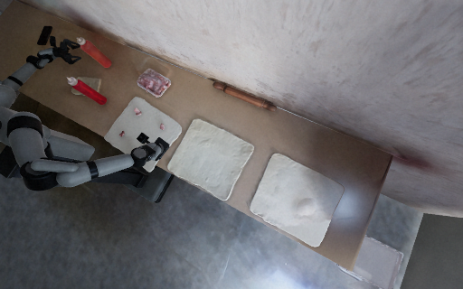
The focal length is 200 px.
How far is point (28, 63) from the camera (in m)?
1.149
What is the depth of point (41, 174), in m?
0.584
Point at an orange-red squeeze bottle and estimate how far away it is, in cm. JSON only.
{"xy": [90, 47], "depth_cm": 119.7}
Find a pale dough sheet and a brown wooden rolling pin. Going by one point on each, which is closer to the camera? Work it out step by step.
Pale dough sheet: at (309, 194), depth ≈ 103.1 cm
Brown wooden rolling pin: at (246, 97), depth ≈ 115.3 cm
Depths: 103.1 < 115.3
Answer: pale dough sheet
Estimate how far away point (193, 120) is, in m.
1.200
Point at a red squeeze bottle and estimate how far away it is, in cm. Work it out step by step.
Pixel: (98, 98)
Edge pixels: (76, 84), (105, 103)
Size in pixels = √((105 - 76)² + (103 - 84)²) = 35 px
Real size ≈ 20.1 cm
Distance = focal length · real size / size in pixels = 200 · 20.1 / 35 = 114.9 cm
